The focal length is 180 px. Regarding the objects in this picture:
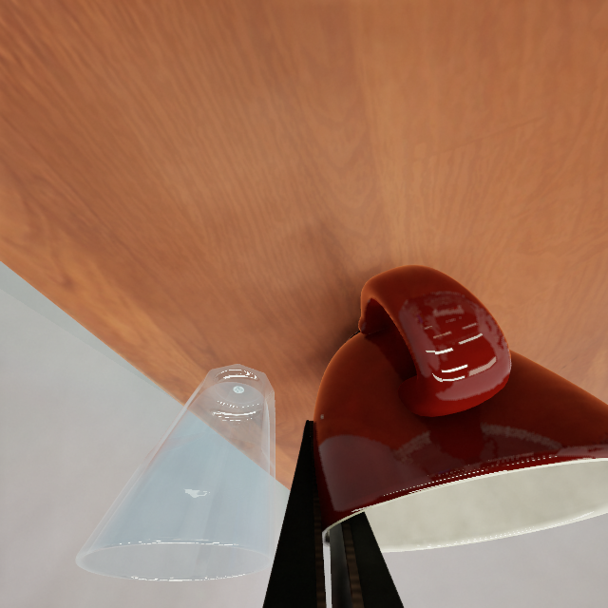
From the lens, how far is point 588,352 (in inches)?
6.36

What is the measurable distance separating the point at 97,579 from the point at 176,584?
0.248 ft

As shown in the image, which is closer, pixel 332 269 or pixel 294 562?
pixel 294 562

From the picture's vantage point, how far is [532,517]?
0.082 m

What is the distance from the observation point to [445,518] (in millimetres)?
97

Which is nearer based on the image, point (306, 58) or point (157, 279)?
point (306, 58)

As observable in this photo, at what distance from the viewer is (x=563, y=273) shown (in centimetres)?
12.3

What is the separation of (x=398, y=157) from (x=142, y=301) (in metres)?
0.175

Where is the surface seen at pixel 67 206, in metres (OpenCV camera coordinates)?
(-0.124, -0.051, 0.095)

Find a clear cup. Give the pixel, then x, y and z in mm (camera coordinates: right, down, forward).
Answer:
[217, 484], at (-39, 81, 81)

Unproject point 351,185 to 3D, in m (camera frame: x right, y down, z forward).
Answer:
(0.025, -0.062, 0.095)

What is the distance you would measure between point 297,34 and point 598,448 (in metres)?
0.152

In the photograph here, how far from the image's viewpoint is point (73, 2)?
65 mm

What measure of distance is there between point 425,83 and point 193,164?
111mm

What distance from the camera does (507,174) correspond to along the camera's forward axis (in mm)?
95

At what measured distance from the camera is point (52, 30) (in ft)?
0.223

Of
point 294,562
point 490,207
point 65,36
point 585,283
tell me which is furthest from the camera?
point 585,283

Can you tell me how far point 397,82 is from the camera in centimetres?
7.8
